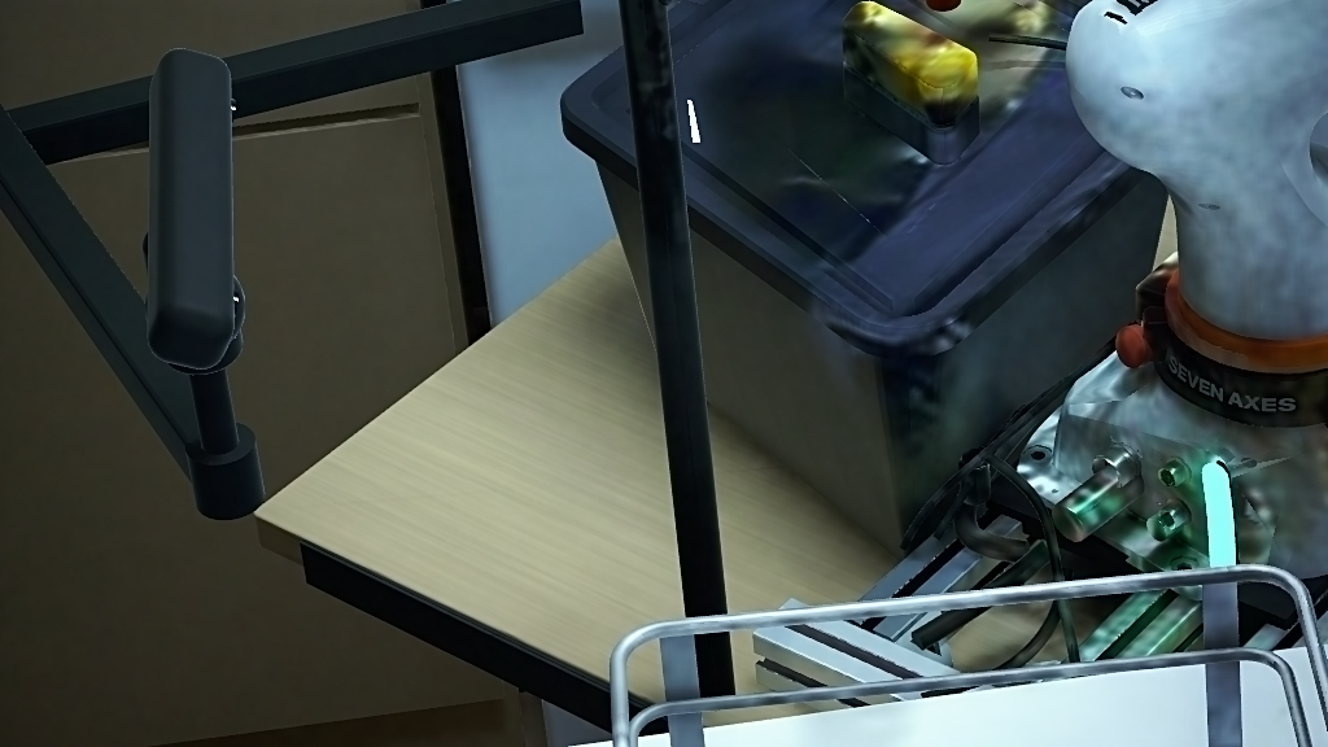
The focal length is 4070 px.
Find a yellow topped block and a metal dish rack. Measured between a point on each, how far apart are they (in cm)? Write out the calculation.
Yellow topped block: pixel (934, 121), depth: about 237.4 cm
Metal dish rack: pixel (680, 717), depth: about 189.0 cm
Offset across the image: about 34.2 cm
Depth offset = 237.4 - 189.0 = 48.4 cm
Distance = sqrt(offset across the image^2 + depth offset^2) = sqrt(34.2^2 + 48.4^2) = 59.3 cm
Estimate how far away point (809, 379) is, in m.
2.382
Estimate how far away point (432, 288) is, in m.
3.019
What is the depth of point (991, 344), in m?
2.339
